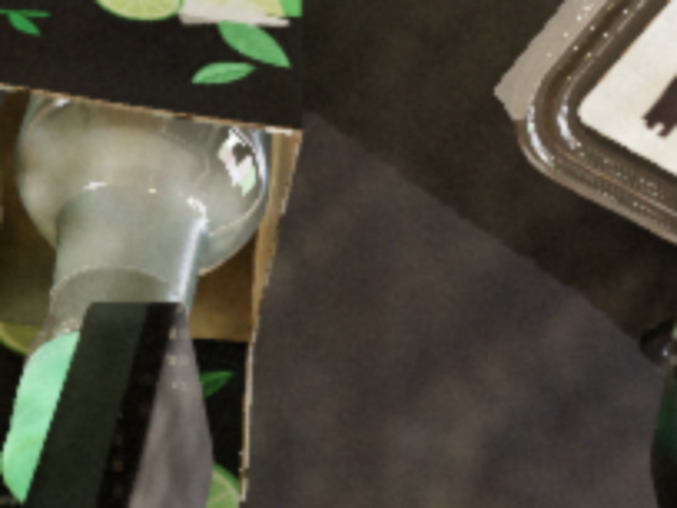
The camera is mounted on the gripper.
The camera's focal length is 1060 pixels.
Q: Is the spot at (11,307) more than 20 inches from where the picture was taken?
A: no
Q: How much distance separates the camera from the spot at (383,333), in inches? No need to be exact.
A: approximately 15 inches
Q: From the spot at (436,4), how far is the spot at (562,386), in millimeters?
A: approximately 176 millimeters
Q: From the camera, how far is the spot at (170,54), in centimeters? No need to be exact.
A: approximately 19 centimeters
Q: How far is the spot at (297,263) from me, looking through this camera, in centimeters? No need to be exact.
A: approximately 36 centimeters
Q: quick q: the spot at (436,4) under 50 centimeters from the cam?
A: yes
